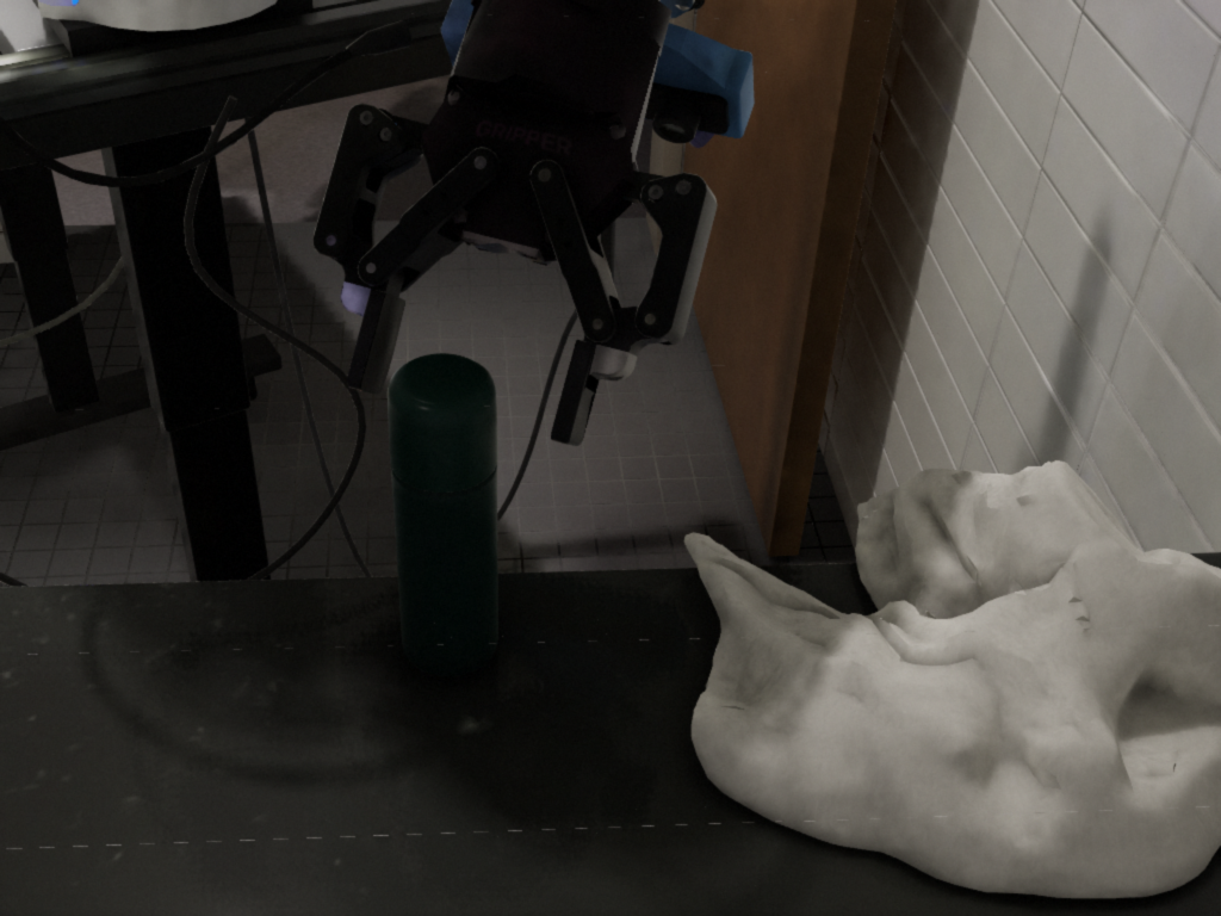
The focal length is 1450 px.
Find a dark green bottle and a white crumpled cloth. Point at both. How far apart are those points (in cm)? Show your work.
Dark green bottle: pixel (460, 588), depth ≈ 54.5 cm
White crumpled cloth: pixel (1061, 710), depth ≈ 51.7 cm
Difference in the image plane ≈ 22.0 cm
Depth difference = 54.5 − 51.7 = 2.8 cm
Straight-line distance = √(difference in the image plane² + depth difference²) = √(22.0² + 2.8²) = 22.2 cm
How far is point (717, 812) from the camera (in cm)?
53.3
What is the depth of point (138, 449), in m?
2.086
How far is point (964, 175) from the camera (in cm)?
152.8
